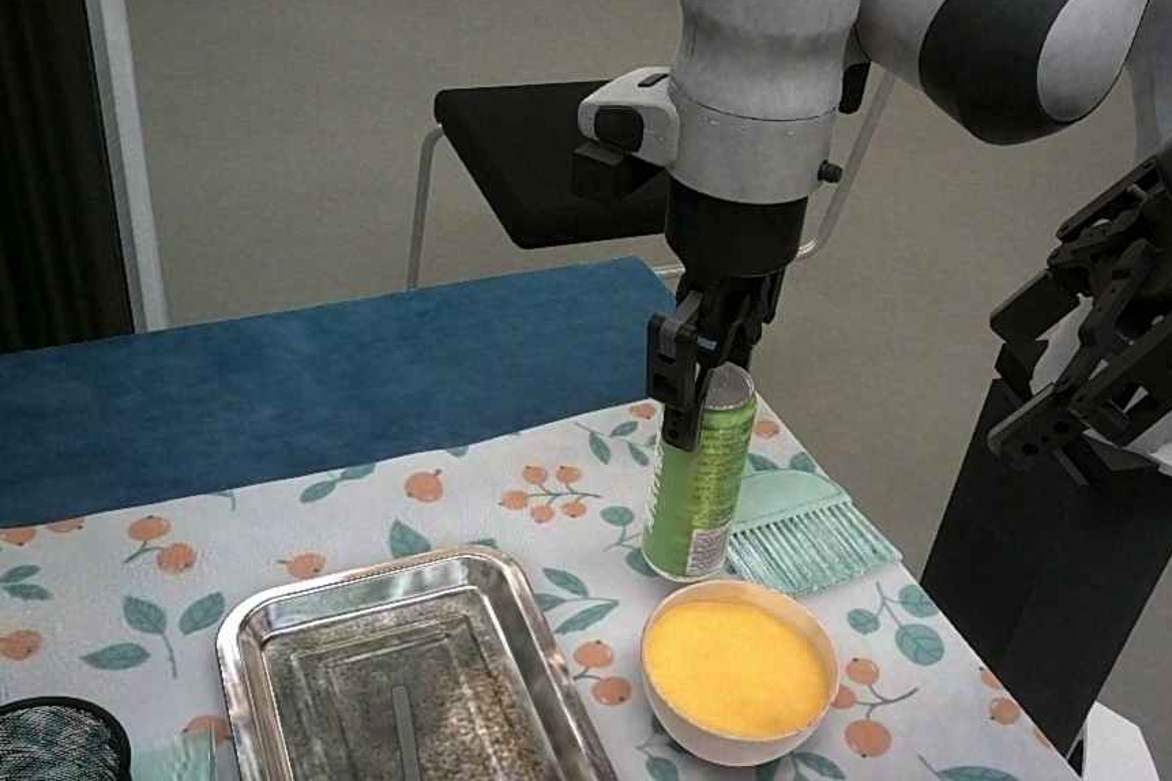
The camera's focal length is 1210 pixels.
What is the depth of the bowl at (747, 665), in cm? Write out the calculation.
Physical span ≈ 12.0 cm
Edge pixels: (665, 598), (805, 738)
Apparent span = √((805 − 665)² + (738 − 598)²) = 198 px
Depth = focal length × physical span / apparent span = 1210 × 12.0 / 198 = 73.3 cm
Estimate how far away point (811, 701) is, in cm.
70.2
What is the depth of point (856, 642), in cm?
79.4
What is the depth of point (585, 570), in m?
0.812
